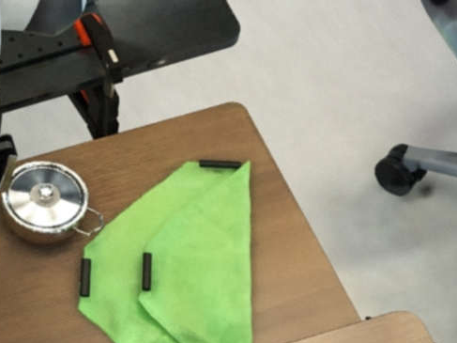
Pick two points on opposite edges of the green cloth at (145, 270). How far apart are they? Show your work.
Actual size: about 19.3 cm
Opposite edges: (80, 272), (250, 269)
Size in the image = sqrt((250 - 80)^2 + (272 - 269)^2) = 170 px
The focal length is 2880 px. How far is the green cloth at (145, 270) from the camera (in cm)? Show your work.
Distance from the camera = focal length * actual size / size in the image = 2880 * 19.3 / 170 = 327.0 cm
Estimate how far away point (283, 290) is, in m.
3.262
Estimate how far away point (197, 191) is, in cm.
332.3
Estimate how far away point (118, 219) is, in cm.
328.7
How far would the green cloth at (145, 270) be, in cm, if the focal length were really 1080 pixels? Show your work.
Distance from the camera = focal length * actual size / size in the image = 1080 * 19.3 / 170 = 122.6 cm
